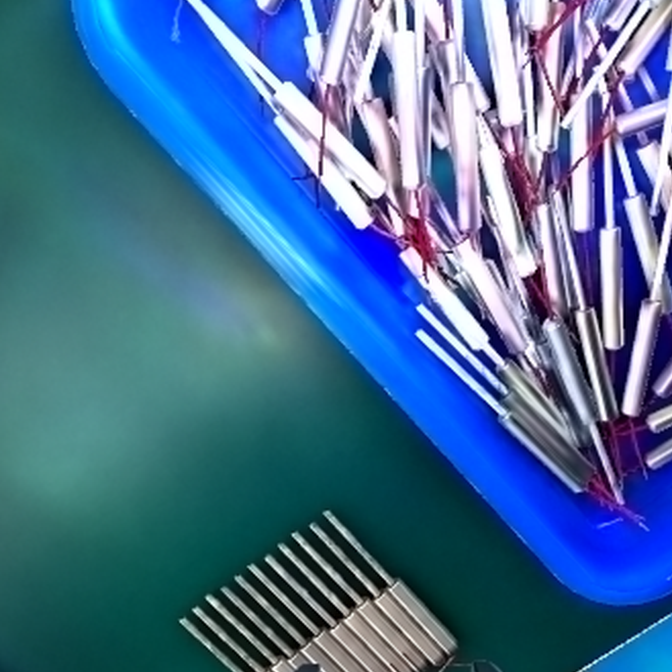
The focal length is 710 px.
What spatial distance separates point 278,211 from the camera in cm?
19.4

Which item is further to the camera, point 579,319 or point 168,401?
point 168,401

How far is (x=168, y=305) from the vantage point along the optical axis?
8.85 inches

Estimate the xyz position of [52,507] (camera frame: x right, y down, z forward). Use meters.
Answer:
(-0.095, 0.059, 0.245)

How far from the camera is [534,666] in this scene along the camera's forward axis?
248 millimetres

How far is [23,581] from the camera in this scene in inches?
9.93

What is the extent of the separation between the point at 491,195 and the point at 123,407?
133 millimetres

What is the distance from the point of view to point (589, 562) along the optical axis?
212mm

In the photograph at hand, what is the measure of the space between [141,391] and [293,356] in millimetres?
50

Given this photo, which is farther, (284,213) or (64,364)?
(64,364)

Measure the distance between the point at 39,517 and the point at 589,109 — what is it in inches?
8.48

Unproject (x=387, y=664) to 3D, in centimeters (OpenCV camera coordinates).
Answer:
(1.8, 11.9, 24.5)

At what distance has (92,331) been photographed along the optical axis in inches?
9.00

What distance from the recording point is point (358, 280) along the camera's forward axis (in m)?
0.205

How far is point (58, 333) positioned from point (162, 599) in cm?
9.9

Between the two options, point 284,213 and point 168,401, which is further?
point 168,401

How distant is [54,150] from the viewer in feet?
0.709
